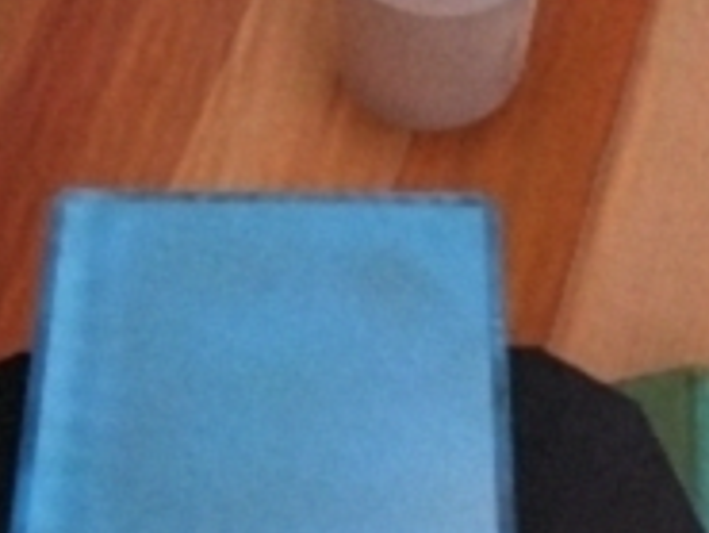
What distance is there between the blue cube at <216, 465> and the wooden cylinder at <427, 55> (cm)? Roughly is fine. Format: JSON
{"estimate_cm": 12}
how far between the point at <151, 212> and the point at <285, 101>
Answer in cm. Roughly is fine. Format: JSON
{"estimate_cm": 13}
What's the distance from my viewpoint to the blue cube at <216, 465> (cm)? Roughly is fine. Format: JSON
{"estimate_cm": 9}
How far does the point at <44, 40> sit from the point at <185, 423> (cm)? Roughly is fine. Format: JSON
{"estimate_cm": 15}
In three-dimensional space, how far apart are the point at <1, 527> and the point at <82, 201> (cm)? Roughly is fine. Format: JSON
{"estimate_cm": 2}
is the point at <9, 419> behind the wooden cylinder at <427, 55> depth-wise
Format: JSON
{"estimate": false}
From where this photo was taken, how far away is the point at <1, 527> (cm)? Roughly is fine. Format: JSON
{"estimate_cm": 9}
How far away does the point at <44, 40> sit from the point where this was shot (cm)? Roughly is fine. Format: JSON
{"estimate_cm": 23}
